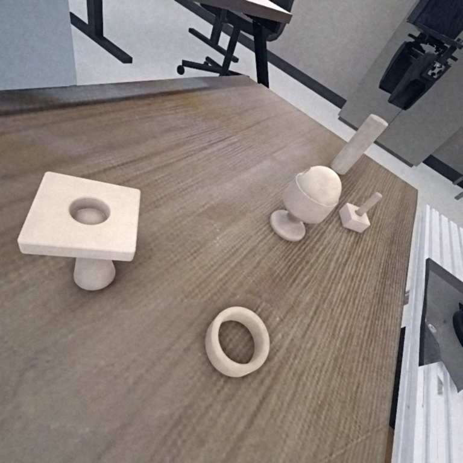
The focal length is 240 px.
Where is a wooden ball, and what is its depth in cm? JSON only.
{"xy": [324, 177], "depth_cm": 21.1}
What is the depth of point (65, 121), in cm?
25.2
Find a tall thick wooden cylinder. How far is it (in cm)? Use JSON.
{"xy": [363, 132], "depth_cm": 35.6}
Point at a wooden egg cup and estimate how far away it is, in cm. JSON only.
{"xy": [314, 210], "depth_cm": 22.0}
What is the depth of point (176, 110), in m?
0.35
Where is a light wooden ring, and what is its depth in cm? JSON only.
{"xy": [262, 331], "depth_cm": 16.7}
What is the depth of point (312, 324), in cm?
20.4
